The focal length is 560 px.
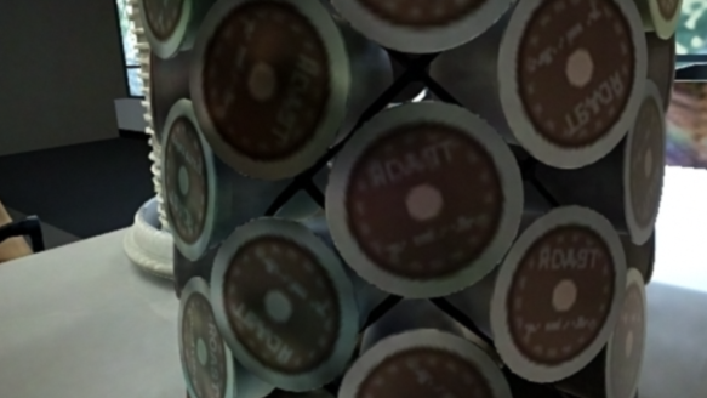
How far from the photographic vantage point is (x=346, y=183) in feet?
0.467

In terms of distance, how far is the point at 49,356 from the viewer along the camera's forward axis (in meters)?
0.304

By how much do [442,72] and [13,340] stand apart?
0.971 feet

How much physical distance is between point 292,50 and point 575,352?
0.116m

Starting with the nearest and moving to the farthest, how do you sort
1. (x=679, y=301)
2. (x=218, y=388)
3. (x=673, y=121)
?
(x=218, y=388) → (x=679, y=301) → (x=673, y=121)

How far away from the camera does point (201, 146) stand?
0.537 feet

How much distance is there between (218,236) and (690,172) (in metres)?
0.614

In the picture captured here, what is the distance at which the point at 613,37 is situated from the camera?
14.5cm

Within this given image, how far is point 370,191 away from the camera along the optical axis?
0.467 ft

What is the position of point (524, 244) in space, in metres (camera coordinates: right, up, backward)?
(0.046, -0.012, -0.150)

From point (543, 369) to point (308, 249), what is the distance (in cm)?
7.5

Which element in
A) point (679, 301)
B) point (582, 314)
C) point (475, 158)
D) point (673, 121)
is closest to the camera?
point (475, 158)

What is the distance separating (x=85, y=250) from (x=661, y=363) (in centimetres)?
42.0

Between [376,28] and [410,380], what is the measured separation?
0.095m

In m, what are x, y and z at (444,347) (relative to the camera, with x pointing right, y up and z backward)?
(0.025, -0.041, -0.156)

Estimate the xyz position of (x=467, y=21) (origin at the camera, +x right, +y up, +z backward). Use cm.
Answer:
(2.6, 4.1, -12.9)

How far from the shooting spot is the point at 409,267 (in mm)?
146

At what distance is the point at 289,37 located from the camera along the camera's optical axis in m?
0.138

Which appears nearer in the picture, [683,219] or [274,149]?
[274,149]

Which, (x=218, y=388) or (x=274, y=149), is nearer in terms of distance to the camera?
(x=274, y=149)

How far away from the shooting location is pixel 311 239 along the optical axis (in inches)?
5.94

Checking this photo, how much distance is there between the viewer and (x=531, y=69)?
136 mm

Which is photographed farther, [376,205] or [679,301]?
[679,301]
